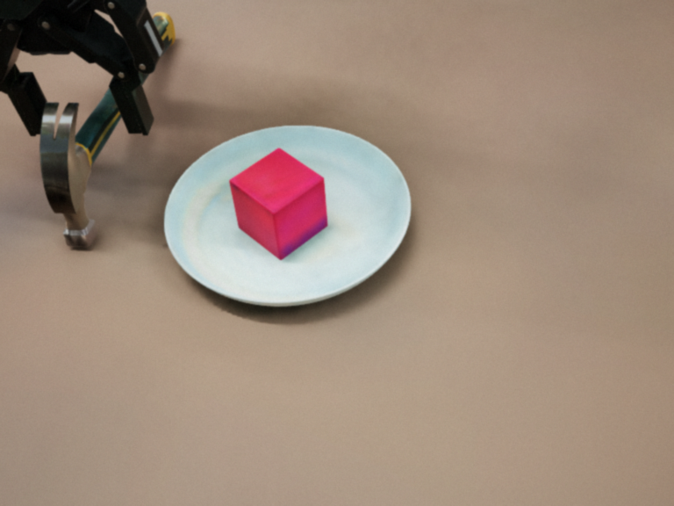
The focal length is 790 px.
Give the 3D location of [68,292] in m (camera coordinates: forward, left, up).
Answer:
(0.571, 0.195, -0.028)

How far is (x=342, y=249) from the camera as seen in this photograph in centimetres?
58.2

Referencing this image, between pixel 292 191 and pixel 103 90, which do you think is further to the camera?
pixel 103 90

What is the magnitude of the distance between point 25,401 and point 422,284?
0.908ft

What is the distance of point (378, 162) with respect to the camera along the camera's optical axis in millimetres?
622

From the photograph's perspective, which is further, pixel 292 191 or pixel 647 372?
pixel 292 191

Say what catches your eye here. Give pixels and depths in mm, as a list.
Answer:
- hammer (56, 167): 551 mm
- red cube (260, 191): 554 mm
- plate (361, 169): 632 mm

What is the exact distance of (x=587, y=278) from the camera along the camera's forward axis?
0.555 metres

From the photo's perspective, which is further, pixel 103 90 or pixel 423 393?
pixel 103 90

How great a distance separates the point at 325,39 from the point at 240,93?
0.365 feet

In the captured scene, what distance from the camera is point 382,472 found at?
18.40 inches

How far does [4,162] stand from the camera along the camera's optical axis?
0.669 meters

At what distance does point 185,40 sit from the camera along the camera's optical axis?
0.777m

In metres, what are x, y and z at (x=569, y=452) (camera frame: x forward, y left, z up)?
(0.470, -0.138, -0.119)

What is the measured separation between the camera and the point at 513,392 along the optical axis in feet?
1.636

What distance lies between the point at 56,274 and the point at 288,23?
1.170ft

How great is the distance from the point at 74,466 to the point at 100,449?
0.059 feet

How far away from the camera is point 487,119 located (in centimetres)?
67.5
